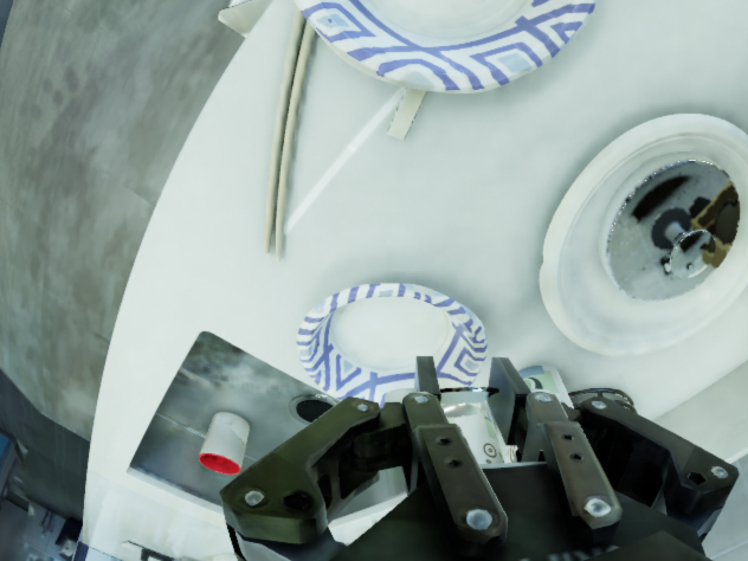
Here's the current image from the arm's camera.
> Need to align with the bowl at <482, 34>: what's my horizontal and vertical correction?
right: 1.9 cm / up: 16.9 cm
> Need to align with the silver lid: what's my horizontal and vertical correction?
right: 17.5 cm / up: 6.3 cm
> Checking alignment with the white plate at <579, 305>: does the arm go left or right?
right
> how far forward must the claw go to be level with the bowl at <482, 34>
about 5.6 cm
